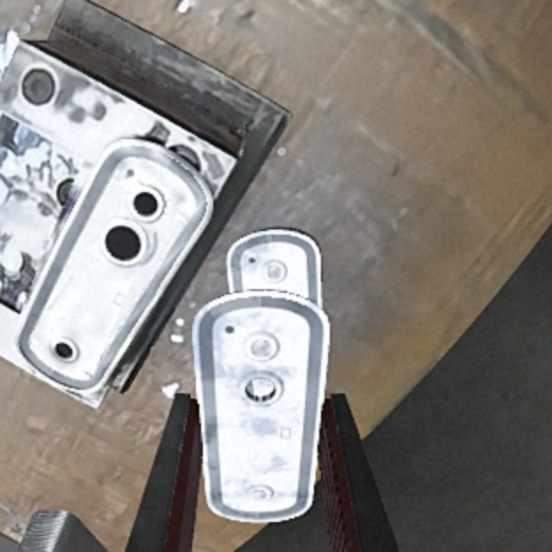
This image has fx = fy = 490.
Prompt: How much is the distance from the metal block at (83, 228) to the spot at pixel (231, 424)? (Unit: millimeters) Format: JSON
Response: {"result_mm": 77}

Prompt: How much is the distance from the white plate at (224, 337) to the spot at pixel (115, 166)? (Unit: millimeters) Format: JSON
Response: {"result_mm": 59}

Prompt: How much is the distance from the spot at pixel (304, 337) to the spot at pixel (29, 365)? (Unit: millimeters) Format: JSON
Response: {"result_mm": 104}

